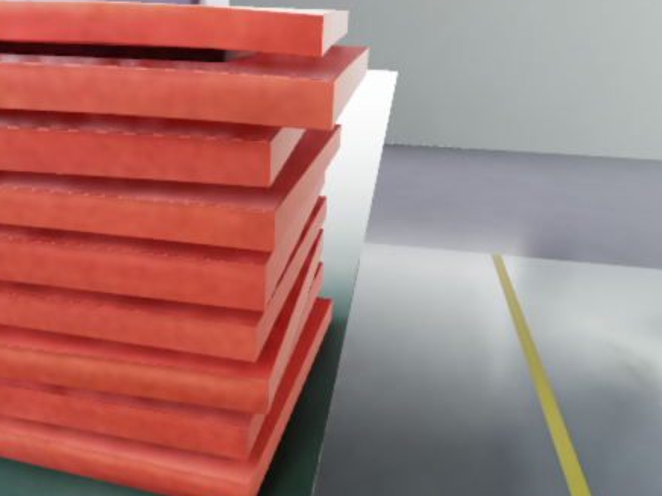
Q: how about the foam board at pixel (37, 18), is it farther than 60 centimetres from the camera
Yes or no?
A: no
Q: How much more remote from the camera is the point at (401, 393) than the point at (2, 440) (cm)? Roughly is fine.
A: 143 centimetres
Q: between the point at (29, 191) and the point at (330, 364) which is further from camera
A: the point at (330, 364)
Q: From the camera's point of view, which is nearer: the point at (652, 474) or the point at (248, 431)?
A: the point at (248, 431)
